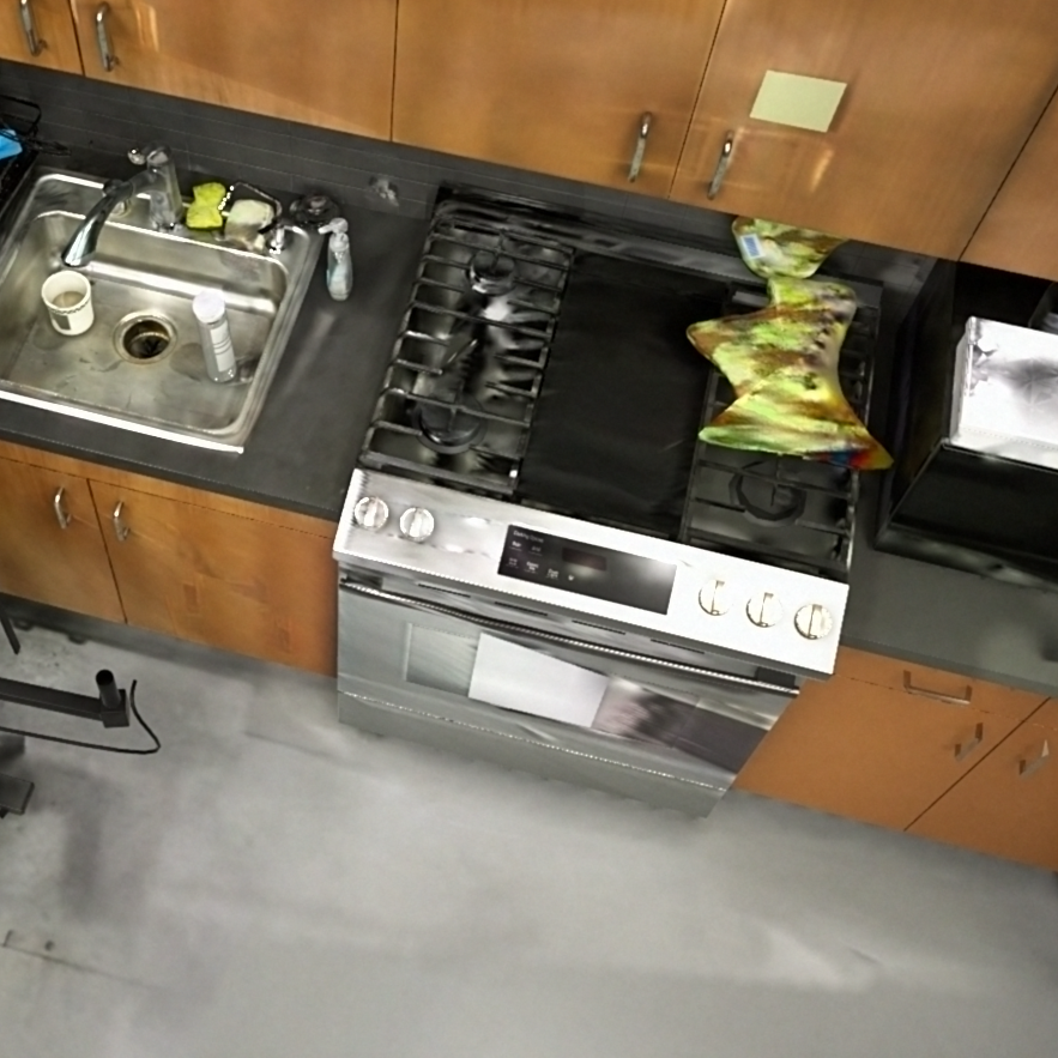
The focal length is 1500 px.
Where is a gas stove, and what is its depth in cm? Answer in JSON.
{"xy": [507, 489], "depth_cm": 228.0}
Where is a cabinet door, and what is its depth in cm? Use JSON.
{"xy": [273, 581], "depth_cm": 271.6}
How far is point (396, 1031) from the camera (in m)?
2.798
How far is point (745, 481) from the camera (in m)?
2.313
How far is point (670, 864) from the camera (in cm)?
296.0
